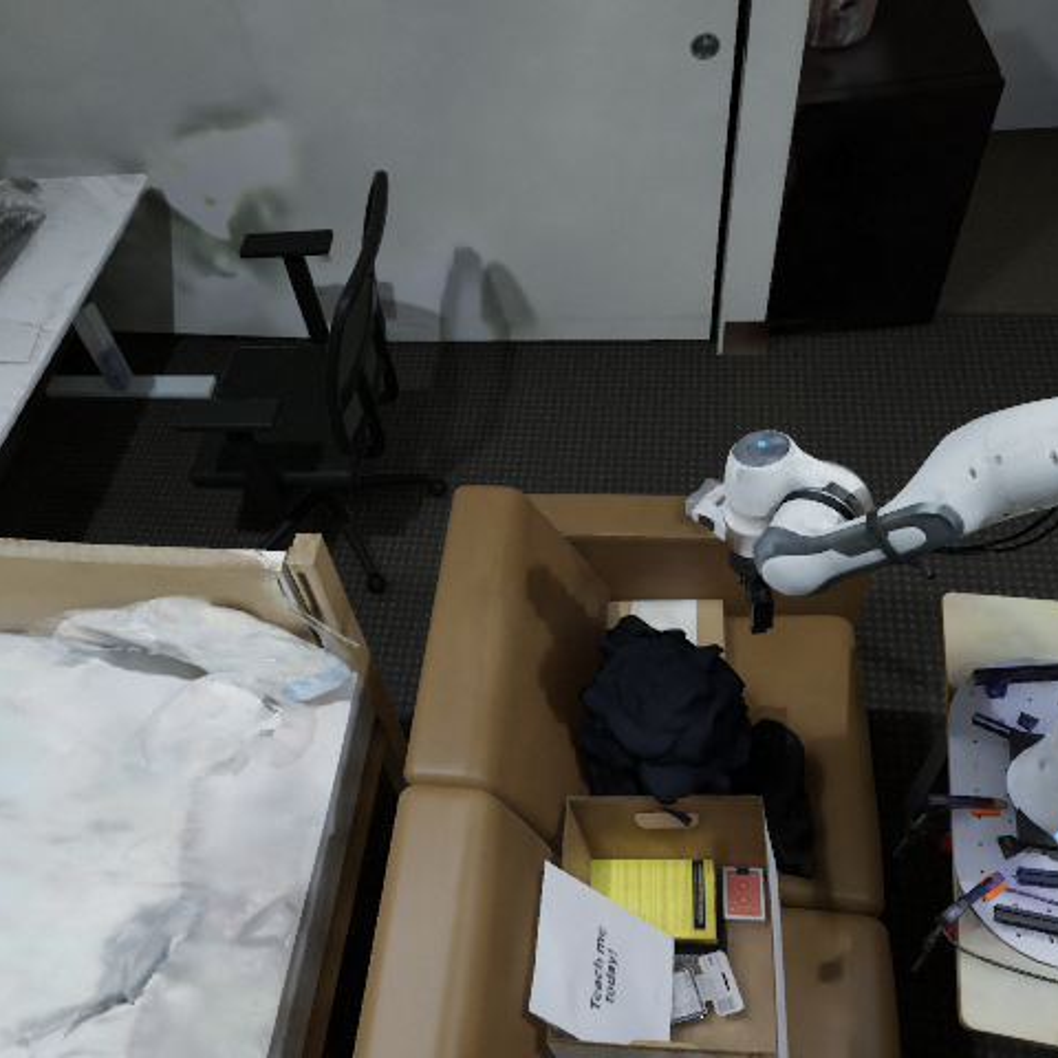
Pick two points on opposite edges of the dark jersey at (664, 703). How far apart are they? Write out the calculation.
Actual size ≈ 28.8 cm
Endpoints: (664, 630), (664, 804)
Apparent size = 804 - 630 = 174 px
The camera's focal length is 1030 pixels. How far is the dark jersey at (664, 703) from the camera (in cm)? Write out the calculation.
Distance = focal length * actual size / apparent size = 1030 * 28.8 / 174 = 170.5 cm
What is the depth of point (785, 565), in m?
1.224
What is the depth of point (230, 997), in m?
1.602
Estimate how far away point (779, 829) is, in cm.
175.8
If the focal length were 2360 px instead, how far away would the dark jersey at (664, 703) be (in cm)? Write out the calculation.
Distance = focal length * actual size / apparent size = 2360 * 28.8 / 174 = 390.6 cm
